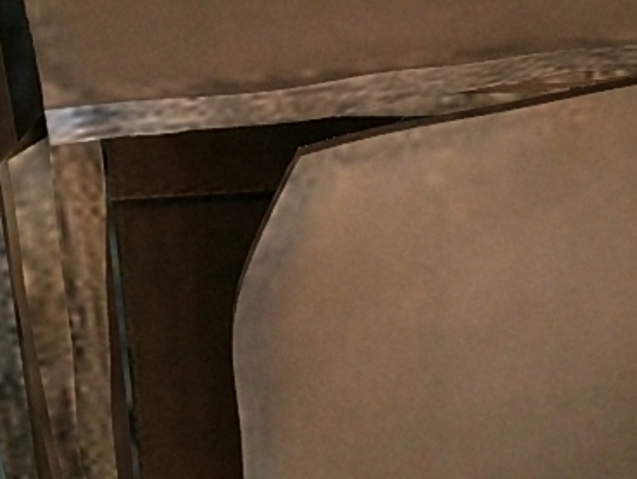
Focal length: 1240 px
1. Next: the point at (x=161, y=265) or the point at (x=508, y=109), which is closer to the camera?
the point at (x=508, y=109)
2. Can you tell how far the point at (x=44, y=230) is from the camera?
~7.8 inches
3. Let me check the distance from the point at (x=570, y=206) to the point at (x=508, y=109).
~0.9 inches
